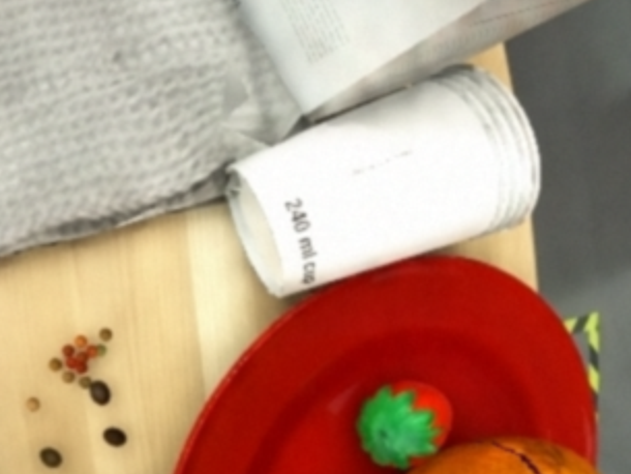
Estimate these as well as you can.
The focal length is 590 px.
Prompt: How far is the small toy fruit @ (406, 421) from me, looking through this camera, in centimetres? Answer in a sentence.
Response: The image puts the small toy fruit @ (406, 421) at a depth of 23.7 centimeters.

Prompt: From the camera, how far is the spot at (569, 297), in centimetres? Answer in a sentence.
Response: The distance from the camera to the spot at (569, 297) is 174.3 centimeters.

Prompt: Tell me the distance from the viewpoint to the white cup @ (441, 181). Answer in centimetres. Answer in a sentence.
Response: The distance between the lens and the white cup @ (441, 181) is 21.8 centimeters.

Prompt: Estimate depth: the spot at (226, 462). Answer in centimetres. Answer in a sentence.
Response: In camera coordinates, the spot at (226, 462) has a depth of 22.5 centimeters.

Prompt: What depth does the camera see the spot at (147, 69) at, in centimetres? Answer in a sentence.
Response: The camera sees the spot at (147, 69) at a depth of 22.6 centimeters.

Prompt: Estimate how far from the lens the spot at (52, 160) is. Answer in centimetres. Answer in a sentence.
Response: The estimated depth of the spot at (52, 160) from the camera is 20.7 centimeters.

